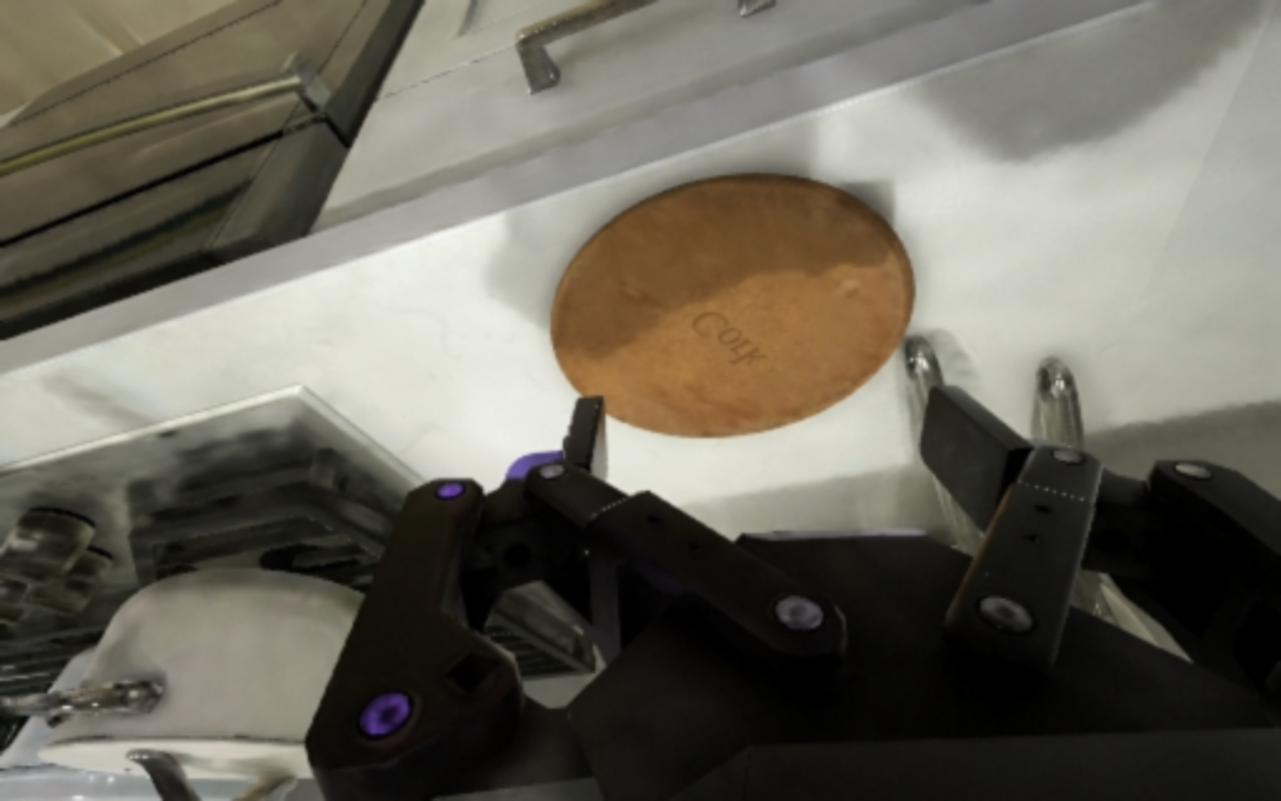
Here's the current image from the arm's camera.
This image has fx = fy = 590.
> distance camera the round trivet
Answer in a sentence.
The depth is 31.6 cm.
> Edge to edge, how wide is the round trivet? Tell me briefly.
Somewhere near 17.7 cm.
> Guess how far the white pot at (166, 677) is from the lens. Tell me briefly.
36.1 cm from the camera.
